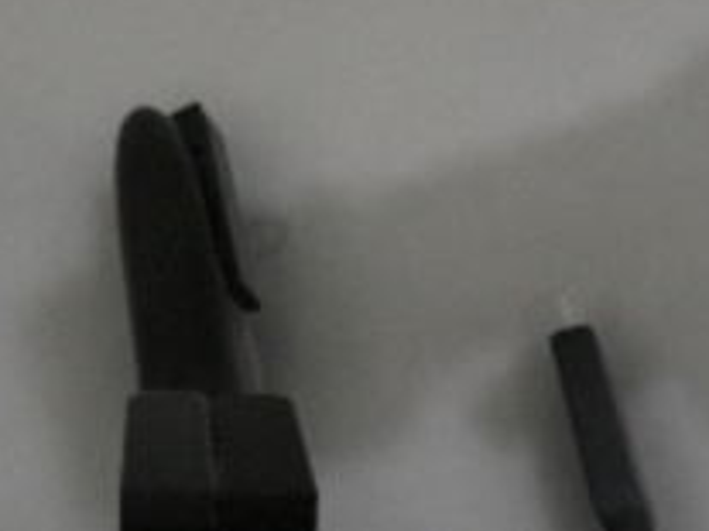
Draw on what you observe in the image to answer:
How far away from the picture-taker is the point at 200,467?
10.5 centimetres

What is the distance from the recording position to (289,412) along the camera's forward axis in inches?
4.54

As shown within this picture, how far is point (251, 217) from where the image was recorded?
0.238m

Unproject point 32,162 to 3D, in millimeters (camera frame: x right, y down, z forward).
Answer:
(-68, -21, 258)

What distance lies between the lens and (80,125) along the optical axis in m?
0.262

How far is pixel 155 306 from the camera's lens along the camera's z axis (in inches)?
7.78

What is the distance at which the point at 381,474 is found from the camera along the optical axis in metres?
0.202

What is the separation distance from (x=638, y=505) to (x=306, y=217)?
0.084 meters

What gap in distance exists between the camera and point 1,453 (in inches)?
8.45

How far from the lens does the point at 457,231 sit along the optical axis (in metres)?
0.229

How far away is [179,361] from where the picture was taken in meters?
0.190

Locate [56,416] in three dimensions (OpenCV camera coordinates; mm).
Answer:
(-52, 27, 218)

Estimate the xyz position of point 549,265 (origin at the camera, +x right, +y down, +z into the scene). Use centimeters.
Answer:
(3.2, 0.0, 22.1)
